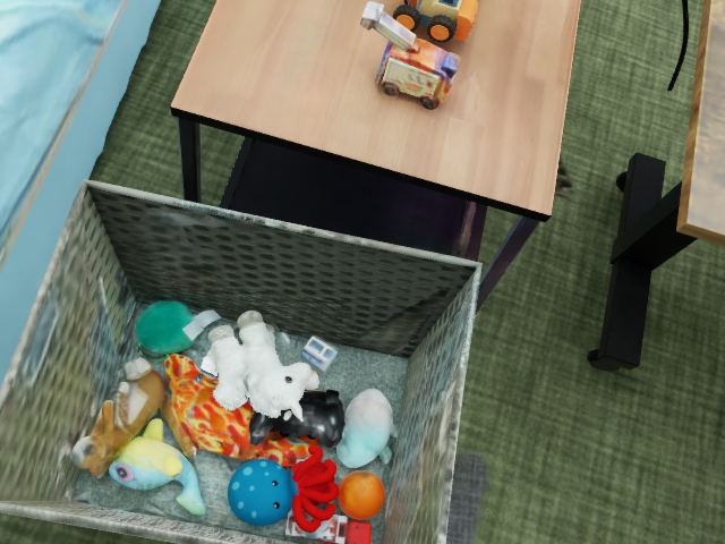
- Along the viewing direction, how far away is the toy orange at column 361, row 490?
- 95.1 centimeters
- How far back from the lens is the small box at column 318, row 358?
- 104.6 centimeters
- the camera and the white stuffed toy unicorn at column 254, row 376 less than 70 centimeters apart?
- nope
- Measure how far the toy orange at column 361, row 490 and the white stuffed toy unicorn at column 254, row 376 are from each other.
- 23.4 centimeters
- How far does the camera sit from the green plush toy at column 168, row 317?
- 102.6 centimeters
- depth from camera for point column 0, row 347
- 91.0 centimeters
